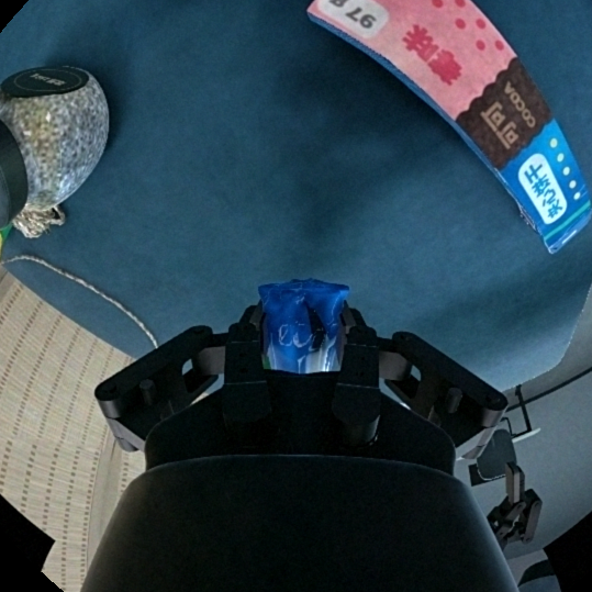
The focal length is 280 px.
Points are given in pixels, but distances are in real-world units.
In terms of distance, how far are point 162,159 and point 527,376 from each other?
0.805 metres

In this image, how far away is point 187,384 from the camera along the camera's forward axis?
0.352 ft

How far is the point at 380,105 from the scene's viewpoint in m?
0.132

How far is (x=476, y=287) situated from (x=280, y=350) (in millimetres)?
232

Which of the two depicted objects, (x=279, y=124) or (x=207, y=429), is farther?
(x=279, y=124)

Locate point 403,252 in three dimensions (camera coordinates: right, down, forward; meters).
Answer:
(0.092, -0.037, 0.222)

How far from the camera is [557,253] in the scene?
0.204m

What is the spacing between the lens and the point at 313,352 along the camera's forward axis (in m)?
0.138

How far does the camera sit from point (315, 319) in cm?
13.0

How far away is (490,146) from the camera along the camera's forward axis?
10.0cm

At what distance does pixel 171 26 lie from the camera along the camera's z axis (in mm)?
93

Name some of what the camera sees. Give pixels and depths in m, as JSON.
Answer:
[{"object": "clear jar", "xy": [56, 158], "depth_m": 0.093}, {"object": "cookie box", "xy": [372, 14], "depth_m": 0.063}, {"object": "blue packet", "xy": [312, 324], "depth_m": 0.129}]

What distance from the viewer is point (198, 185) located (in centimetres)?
18.0

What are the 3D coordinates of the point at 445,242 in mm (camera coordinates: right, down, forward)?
(128, -45, 210)

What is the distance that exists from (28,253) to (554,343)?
2.876 feet

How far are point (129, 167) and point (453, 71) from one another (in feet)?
0.701

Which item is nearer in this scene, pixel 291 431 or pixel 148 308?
pixel 291 431

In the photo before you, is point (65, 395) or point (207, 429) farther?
point (65, 395)
